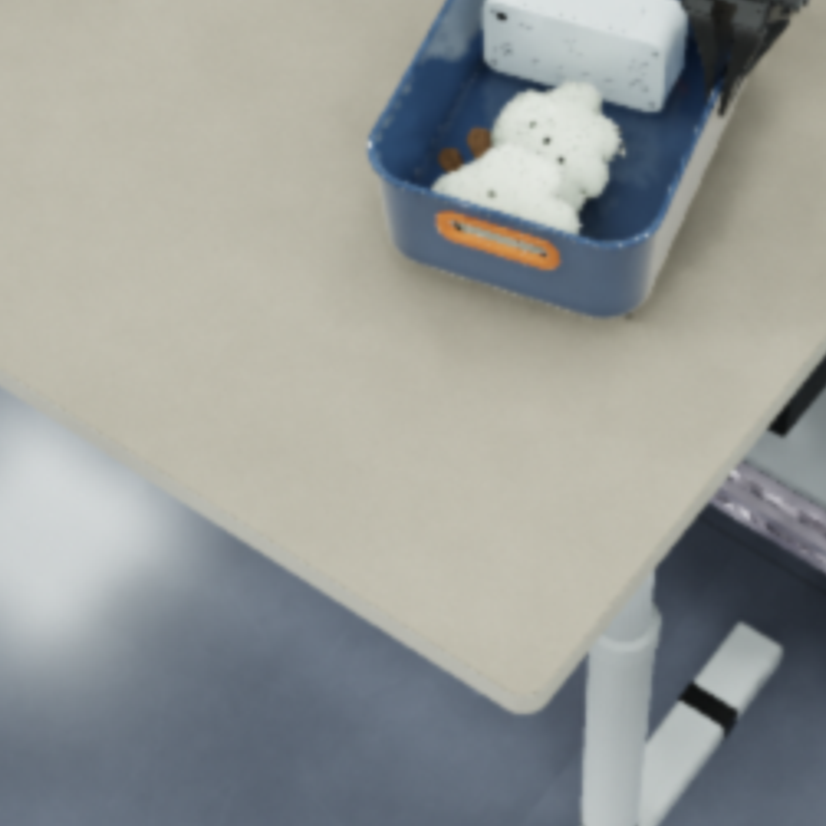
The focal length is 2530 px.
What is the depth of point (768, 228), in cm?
171.3
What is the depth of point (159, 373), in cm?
164.0
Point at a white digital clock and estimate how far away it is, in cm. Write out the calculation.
Position in the image: (534, 21)
Opposite edges: (484, 8), (684, 60)
Size in the image = sqrt((684 - 484)**2 + (60 - 8)**2) = 207 px
True size ~ 14.1 cm
Distance = focal length * true size / size in the image = 2530 * 14.1 / 207 = 172.3 cm
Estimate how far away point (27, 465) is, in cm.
267.6
